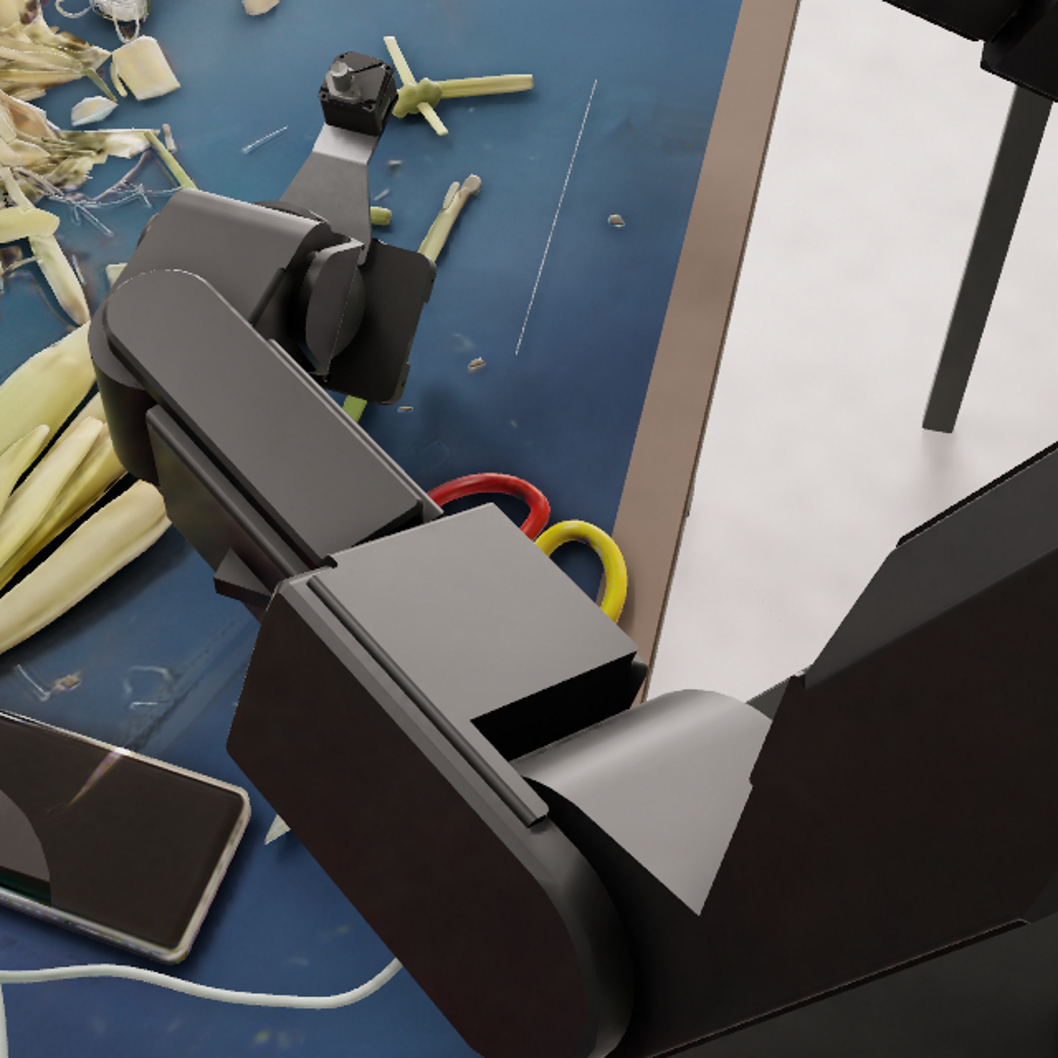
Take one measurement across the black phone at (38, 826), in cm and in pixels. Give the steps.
Real span ≈ 8.0 cm
Edge pixels: (10, 907), (73, 732)
Apparent span = sqrt((73 - 10)^2 + (907 - 732)^2) = 186 px
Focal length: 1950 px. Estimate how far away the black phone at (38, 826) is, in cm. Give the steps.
Distance from the camera = focal length * real span / apparent span = 1950 * 8.0 / 186 = 83.9 cm
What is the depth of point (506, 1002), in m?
0.563
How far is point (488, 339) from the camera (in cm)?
95.9
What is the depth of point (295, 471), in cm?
65.1
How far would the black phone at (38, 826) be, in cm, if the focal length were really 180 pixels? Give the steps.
Distance from the camera = focal length * real span / apparent span = 180 * 8.0 / 186 = 7.7 cm
